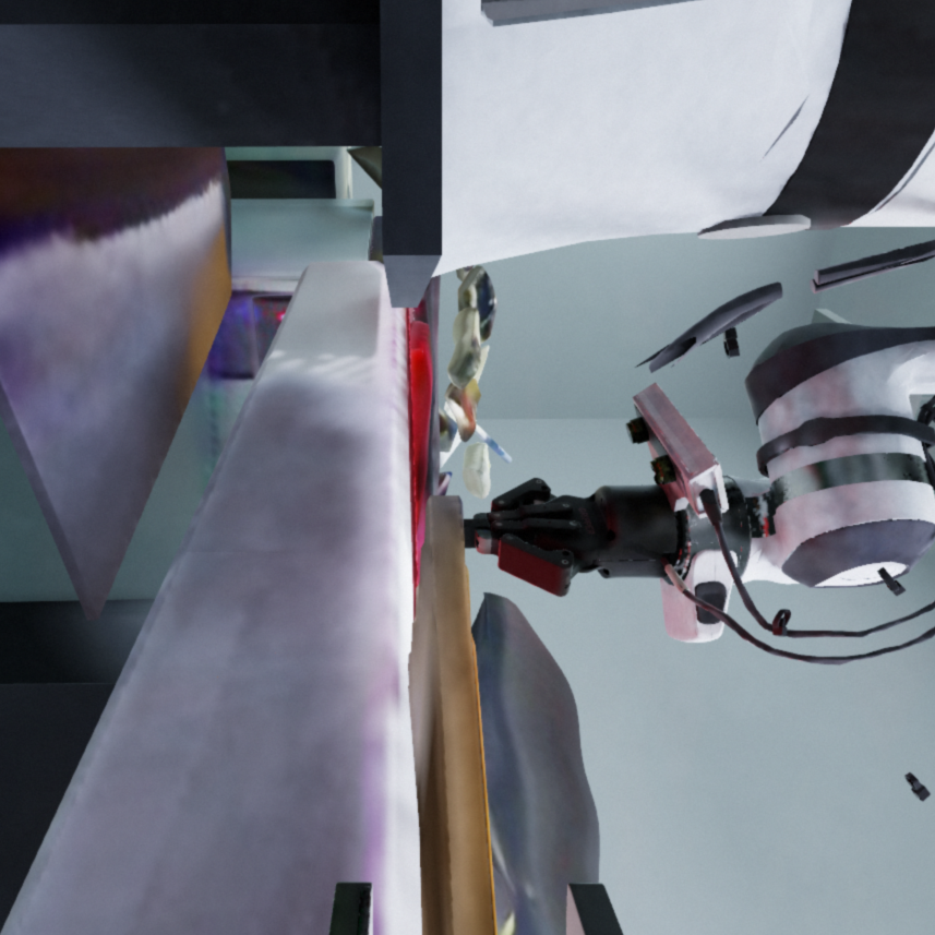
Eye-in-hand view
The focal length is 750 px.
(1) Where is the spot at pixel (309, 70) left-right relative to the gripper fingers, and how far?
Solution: left 4.0 cm
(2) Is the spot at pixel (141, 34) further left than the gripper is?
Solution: yes
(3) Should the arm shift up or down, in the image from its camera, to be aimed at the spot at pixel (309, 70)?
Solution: up
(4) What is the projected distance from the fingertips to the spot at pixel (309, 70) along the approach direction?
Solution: 9.4 cm
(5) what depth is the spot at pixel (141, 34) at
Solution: 19.0 cm
